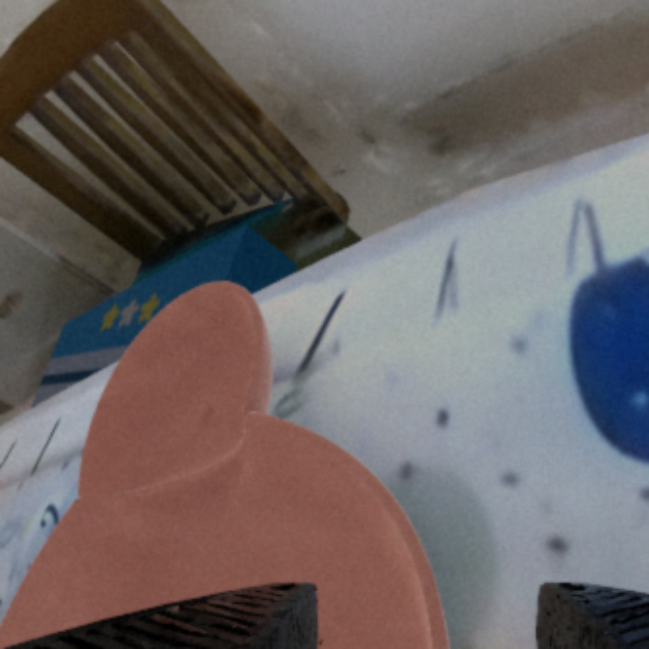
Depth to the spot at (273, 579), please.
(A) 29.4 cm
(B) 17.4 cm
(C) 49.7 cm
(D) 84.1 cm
B
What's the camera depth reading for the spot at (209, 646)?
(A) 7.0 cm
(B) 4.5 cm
A
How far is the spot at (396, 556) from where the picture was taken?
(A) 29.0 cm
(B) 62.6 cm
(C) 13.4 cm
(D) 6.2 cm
C
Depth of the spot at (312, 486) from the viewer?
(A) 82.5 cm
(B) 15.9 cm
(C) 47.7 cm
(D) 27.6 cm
B
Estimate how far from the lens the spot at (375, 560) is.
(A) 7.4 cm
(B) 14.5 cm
B
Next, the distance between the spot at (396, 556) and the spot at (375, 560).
1.3 cm
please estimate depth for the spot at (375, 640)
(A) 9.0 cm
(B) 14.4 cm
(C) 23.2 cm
B
